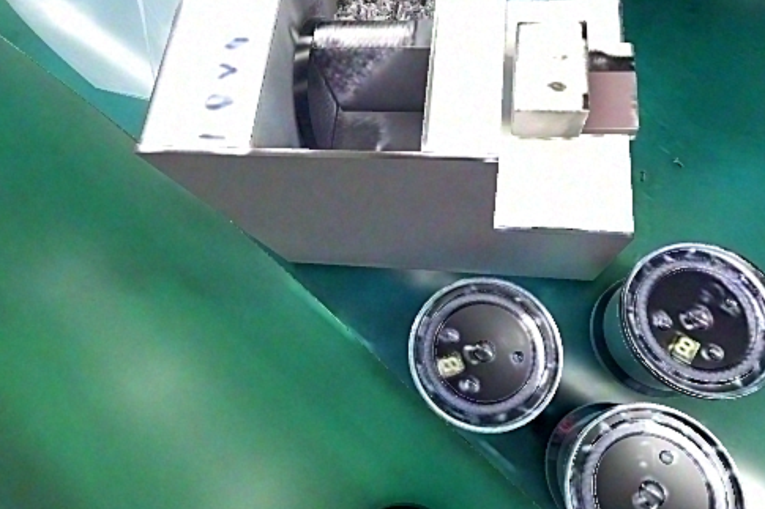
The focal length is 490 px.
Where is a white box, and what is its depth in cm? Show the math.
Position in the image: (522, 177)
Opposite edges: (164, 49), (635, 78)
Span in pixels = sqrt((635 - 164)**2 + (78 - 49)**2) = 472 px
Actual span ~ 21.6 cm
Distance = focal length * actual span / span in pixels = 490 * 21.6 / 472 = 22.4 cm
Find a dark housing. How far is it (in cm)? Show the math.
Position in the image: (481, 367)
Opposite edges: (485, 275), (485, 432)
Span in pixels = 432 - 275 = 157 px
Actual span ~ 7.2 cm
Distance = focal length * actual span / span in pixels = 490 * 7.2 / 157 = 22.5 cm
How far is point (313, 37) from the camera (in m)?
0.221
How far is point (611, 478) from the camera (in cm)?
21.1
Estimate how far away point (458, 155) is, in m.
0.167
